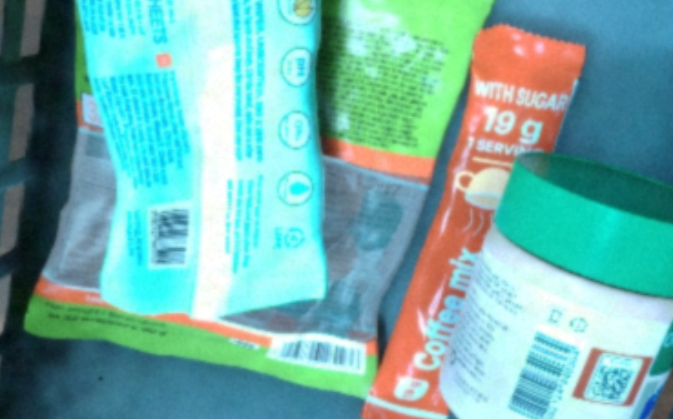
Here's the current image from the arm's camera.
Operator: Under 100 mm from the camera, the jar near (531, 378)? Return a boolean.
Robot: False
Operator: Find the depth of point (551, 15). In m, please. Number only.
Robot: 0.273
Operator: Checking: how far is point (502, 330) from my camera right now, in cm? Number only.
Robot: 24.6
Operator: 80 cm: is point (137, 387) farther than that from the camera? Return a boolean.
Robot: False
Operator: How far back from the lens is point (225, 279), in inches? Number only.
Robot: 10.7
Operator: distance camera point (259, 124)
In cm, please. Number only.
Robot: 25.2
